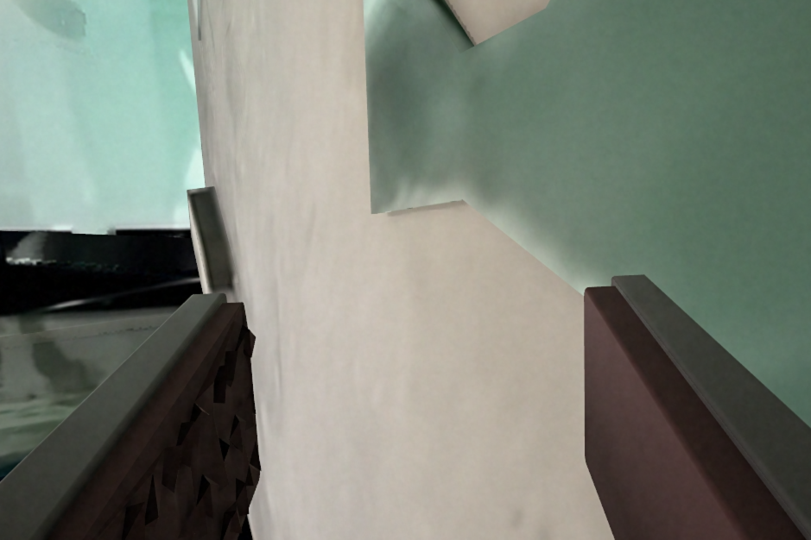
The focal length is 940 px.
State the lateral offset of the spot at pixel (683,158) with respect to the gripper tips. Answer in millimeters.
Right by 41 millimeters.

State the lateral offset of the spot at pixel (736,183) with respect to the gripper tips. Answer in millimeters.
Right by 45 millimeters.

State the lateral offset of the spot at pixel (806,402) with respect to the gripper tips. Answer in millimeters.
Right by 52 millimeters.

In gripper-forward terms, how far away is the spot at pixel (736,183) from the tips? Answer in millimeters.
43 millimeters.

Let me know the depth of the spot at pixel (806,402). Answer in millimeters.
127 millimeters.

Which way in the onboard image, up or down, gets the tool pointing at the spot at pixel (683,158)?
Up.

